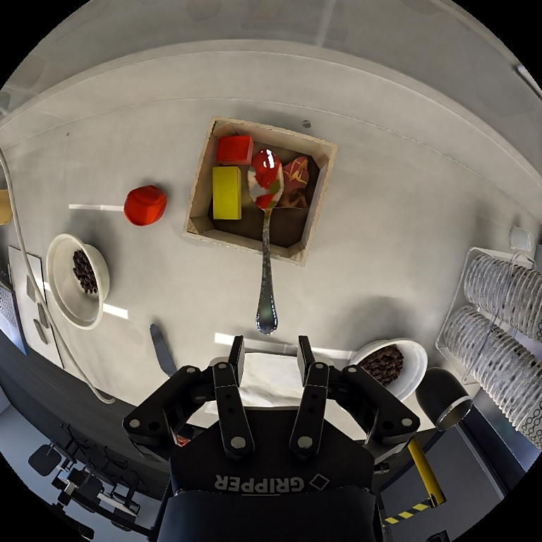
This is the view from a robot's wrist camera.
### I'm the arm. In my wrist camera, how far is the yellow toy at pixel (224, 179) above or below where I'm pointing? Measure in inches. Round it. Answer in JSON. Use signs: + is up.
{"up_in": 6}

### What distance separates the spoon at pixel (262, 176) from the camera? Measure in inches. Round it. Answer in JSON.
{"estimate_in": 10}

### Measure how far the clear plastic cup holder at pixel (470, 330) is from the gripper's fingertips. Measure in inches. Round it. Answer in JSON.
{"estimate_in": 12}

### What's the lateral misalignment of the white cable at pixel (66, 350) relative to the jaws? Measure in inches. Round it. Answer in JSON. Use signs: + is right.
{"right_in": -16}

